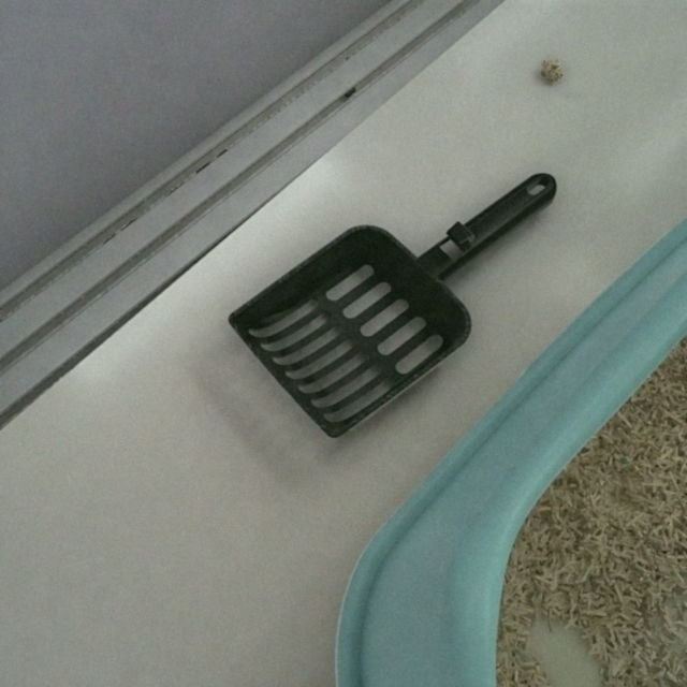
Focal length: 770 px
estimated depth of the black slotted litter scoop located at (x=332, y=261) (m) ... 0.473
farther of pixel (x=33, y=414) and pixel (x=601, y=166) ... pixel (x=601, y=166)
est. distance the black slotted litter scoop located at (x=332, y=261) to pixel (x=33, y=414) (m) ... 0.197
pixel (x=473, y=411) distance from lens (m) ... 0.450
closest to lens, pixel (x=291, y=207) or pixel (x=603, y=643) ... pixel (x=603, y=643)
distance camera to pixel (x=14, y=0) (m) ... 0.384
